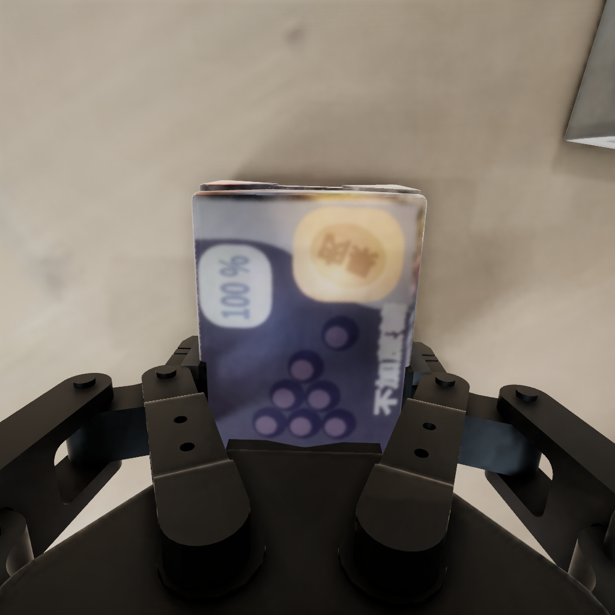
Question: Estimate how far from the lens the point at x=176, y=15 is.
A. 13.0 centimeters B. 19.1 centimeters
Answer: A.

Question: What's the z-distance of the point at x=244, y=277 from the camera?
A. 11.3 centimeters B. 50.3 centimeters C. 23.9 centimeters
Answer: A.

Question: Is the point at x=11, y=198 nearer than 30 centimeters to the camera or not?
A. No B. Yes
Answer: B.

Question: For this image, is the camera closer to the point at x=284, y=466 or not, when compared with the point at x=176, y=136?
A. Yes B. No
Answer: A.

